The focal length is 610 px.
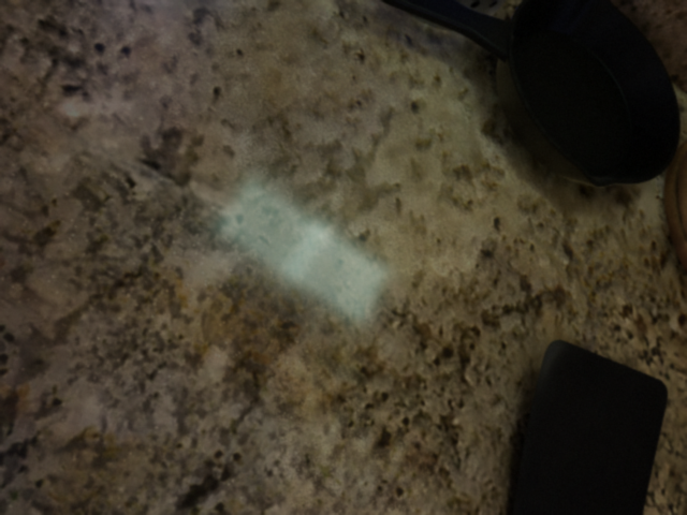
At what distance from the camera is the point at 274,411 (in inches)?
11.90

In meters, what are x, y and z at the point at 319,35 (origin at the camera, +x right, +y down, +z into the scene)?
(-0.015, -0.138, 0.383)

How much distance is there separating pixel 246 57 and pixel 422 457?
246mm

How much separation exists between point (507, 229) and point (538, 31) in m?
0.169

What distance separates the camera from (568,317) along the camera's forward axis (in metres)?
0.398

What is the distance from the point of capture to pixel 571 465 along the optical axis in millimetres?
348

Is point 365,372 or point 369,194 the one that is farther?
point 369,194

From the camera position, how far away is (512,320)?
37.8cm

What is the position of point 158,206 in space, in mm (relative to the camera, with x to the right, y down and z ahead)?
(-93, -26, 309)

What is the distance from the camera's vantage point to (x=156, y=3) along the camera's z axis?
34.3 centimetres

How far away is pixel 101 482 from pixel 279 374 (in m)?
0.093

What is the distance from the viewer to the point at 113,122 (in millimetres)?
313

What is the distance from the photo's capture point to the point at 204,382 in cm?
29.3

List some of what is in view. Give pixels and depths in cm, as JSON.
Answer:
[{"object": "black spatula", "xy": [596, 424], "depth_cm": 35.8}, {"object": "small round black pan", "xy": [587, 108], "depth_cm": 46.0}]

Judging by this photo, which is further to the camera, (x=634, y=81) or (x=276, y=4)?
(x=634, y=81)

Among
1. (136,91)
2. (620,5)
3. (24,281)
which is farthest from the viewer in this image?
(620,5)

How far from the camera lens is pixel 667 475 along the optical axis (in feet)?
1.285

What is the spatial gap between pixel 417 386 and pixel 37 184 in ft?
0.717
